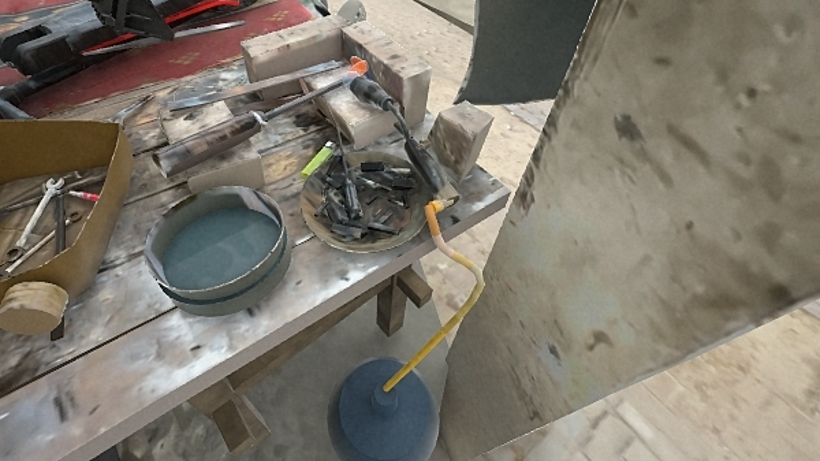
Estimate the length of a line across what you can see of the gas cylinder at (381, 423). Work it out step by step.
Actual span ≈ 23.0 cm
Opposite edges: (332, 443), (437, 401)
Span in the image = √((437 − 332)² + (443 − 401)²) = 113 px
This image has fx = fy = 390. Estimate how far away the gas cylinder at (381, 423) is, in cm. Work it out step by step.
Depth = focal length × actual span ÷ span in the image = 390 × 23.0 ÷ 113 = 79.4 cm
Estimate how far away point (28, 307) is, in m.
0.369
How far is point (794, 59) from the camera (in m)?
0.263
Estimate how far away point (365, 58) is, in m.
0.680
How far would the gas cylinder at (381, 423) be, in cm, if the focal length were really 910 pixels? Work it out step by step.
Depth = focal length × actual span ÷ span in the image = 910 × 23.0 ÷ 113 = 185.2 cm
